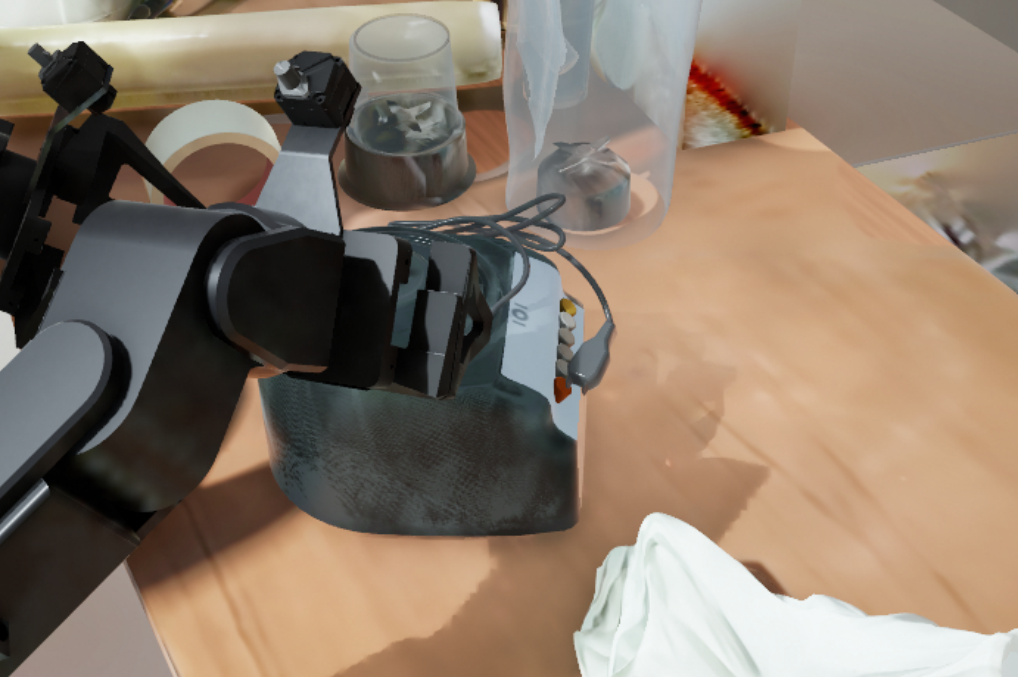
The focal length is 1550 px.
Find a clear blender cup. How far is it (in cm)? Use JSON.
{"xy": [402, 118], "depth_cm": 105.5}
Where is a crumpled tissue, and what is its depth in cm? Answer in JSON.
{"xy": [718, 664], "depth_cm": 73.0}
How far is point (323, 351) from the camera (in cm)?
62.9
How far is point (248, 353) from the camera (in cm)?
59.2
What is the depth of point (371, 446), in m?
0.81
